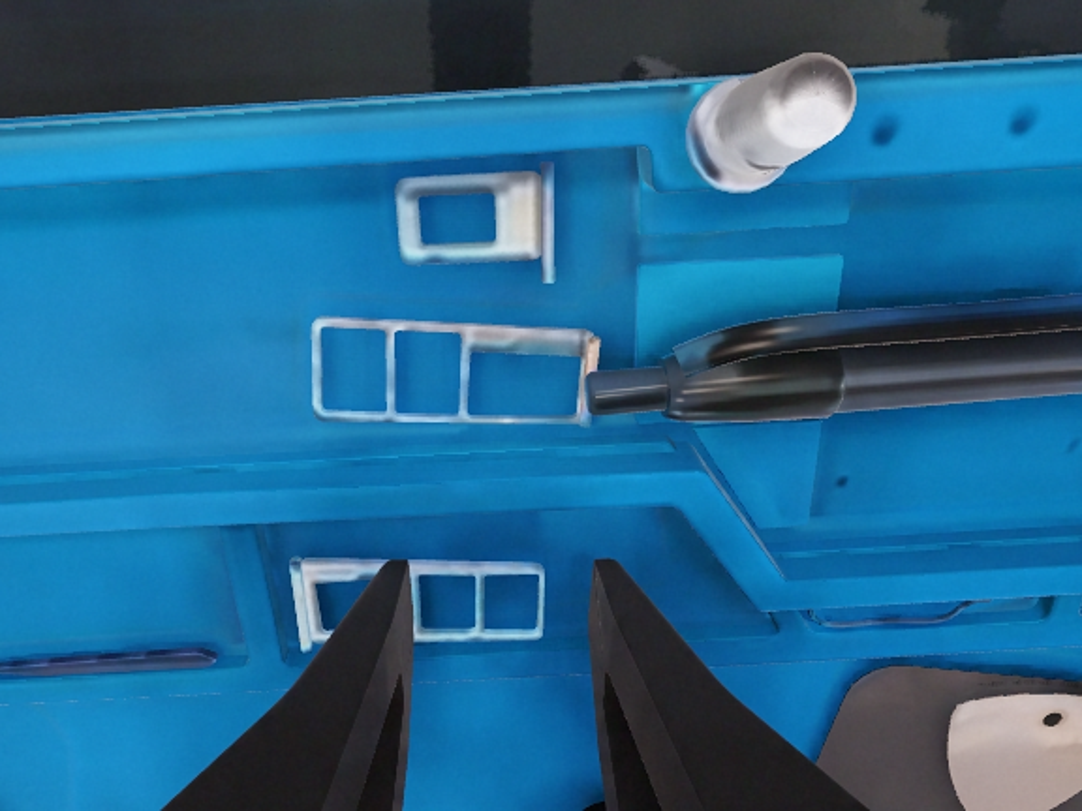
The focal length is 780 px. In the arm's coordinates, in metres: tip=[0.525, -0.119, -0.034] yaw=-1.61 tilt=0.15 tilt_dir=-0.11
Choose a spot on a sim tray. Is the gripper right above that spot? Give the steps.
Sim tray: at (479, 575)
Going straight down, the gripper lands at: (499, 565)
Error right in the image ≈ -0.003 m
Error up in the image ≈ -0.002 m
Image right, in the arm's axes = (cos(yaw), sin(yaw)) = (cos(-1.61), sin(-1.61)) = (-0.039, -0.999)
Image up, in the arm's axes = (-sin(yaw), cos(yaw)) = (0.999, -0.039)
Move = error right × image right + error up × image up = -0.003 × (-0.039, -0.999) + (-0.002) × (0.999, -0.039) = (-0.002, 0.003) m
New position = tip + move = (0.525, -0.119) + (-0.002, 0.003) = (0.523, -0.116) m
Length of the move = √((-0.002)² + 0.003²) = 0.004 m
Lined up (within 0.02 m)? 0.004 < 0.02, so yes
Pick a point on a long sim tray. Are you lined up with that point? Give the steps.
Long sim tray: at (504, 333)
Going straight down, the gripper lands at: (499, 565)
Error right in the image ≈ 0.001 m
Error up in the image ≈ 0.036 m
Image right, in the arm's axes = (cos(yaw), sin(yaw)) = (cos(-1.61), sin(-1.61)) = (-0.039, -0.999)
Image up, in the arm's axes = (-sin(yaw), cos(yaw)) = (0.999, -0.039)
Move = error right × image right + error up × image up = 0.001 × (-0.039, -0.999) + 0.036 × (0.999, -0.039) = (0.036, -0.002) m
New position = tip + move = (0.525, -0.119) + (0.036, -0.002) = (0.561, -0.121) m
Length of the move = √(0.036² + (-0.002)²) = 0.036 m
Lined up (within 0.02 m)? 0.036 ≥ 0.02, so no
